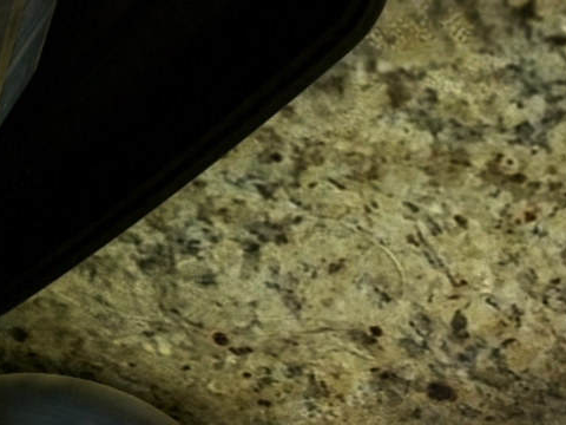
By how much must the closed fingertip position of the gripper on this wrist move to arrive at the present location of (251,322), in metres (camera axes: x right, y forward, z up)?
(-0.012, 0.222, -0.020)

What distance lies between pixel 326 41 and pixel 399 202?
3.58 inches

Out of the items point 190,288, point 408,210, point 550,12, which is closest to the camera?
point 550,12

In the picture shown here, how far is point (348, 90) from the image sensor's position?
11.14 inches

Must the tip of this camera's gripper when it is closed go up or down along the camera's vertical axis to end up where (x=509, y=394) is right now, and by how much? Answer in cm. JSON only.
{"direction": "down", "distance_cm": 5.0}

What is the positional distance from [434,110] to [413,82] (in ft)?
0.040

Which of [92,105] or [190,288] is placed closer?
[92,105]

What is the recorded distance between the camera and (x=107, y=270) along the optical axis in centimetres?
34.3

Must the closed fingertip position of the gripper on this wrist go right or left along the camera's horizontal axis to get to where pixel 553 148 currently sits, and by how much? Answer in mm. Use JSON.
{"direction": "right", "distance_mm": 88}

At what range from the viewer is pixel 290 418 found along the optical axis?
0.381 m

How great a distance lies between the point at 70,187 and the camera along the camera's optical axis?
301 mm

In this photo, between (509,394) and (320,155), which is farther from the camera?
(509,394)

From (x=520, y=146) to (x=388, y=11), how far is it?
0.064 m

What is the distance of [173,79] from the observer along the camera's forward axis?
284mm

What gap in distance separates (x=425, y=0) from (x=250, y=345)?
0.161 metres

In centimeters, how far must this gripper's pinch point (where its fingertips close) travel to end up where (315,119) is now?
17.2

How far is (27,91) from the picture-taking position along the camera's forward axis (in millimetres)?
294

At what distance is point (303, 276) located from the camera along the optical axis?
1.089 feet

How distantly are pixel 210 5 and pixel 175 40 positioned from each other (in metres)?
0.017

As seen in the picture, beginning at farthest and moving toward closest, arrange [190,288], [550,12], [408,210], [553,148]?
[190,288], [408,210], [553,148], [550,12]

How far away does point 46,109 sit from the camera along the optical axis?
0.985 feet

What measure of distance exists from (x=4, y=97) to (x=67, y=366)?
0.553 ft

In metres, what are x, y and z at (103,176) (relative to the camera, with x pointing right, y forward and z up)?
(-0.059, 0.286, 0.012)

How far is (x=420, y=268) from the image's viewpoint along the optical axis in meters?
0.322

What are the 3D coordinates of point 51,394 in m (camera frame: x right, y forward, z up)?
(-0.090, 0.339, -0.071)

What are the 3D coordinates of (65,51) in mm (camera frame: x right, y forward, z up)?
(-71, 283, 52)
